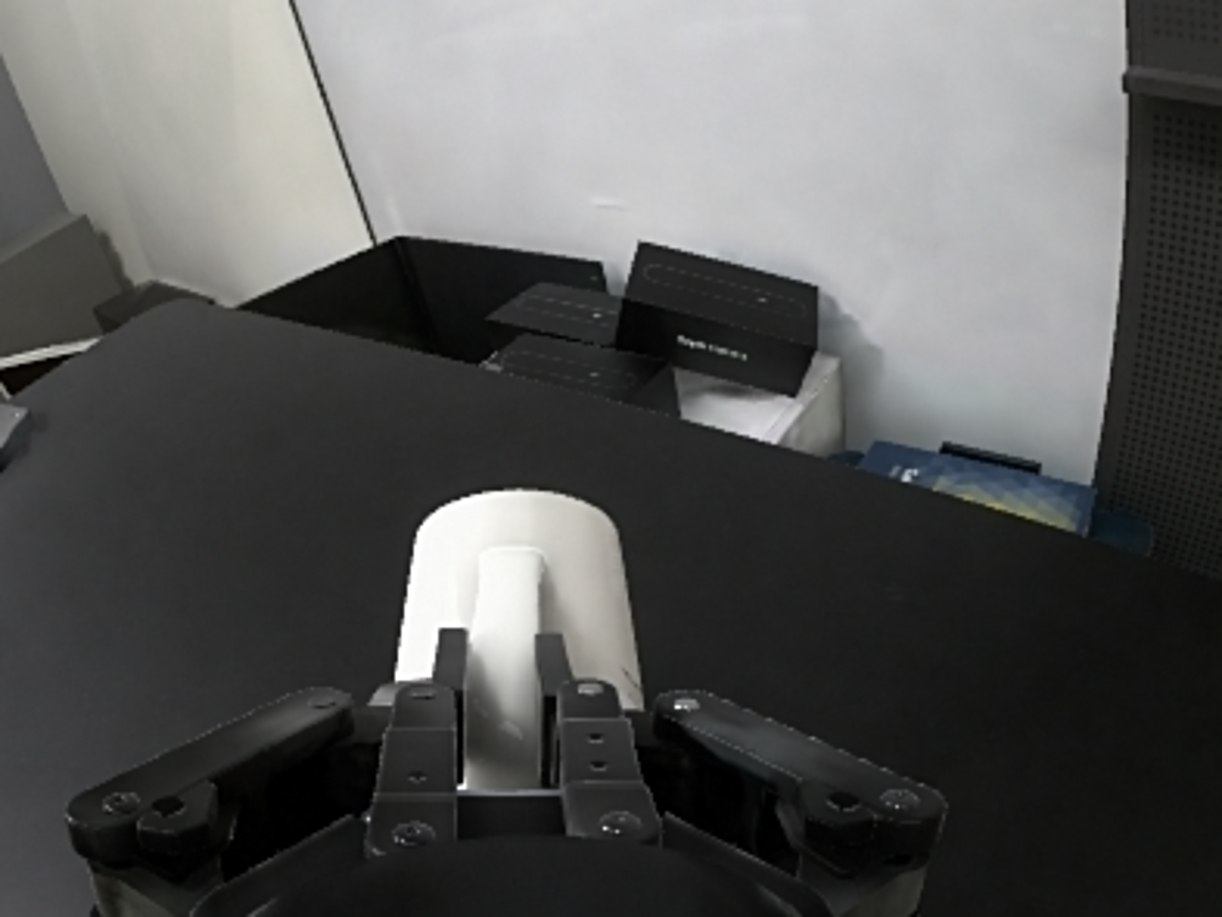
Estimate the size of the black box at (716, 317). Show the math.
Physical span ≈ 19.7 cm
Edge pixels: (625, 294), (817, 344)
Span in pixels = √((817 − 625)² + (344 − 294)²) = 198 px
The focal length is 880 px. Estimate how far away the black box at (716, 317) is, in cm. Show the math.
Depth = focal length × physical span ÷ span in pixels = 880 × 19.7 ÷ 198 = 87.6 cm
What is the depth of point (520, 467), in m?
0.543
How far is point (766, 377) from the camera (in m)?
0.863
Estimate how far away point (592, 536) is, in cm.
26.6
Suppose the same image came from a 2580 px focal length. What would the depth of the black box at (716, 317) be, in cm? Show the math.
Depth = focal length × physical span ÷ span in pixels = 2580 × 19.7 ÷ 198 = 256.7 cm
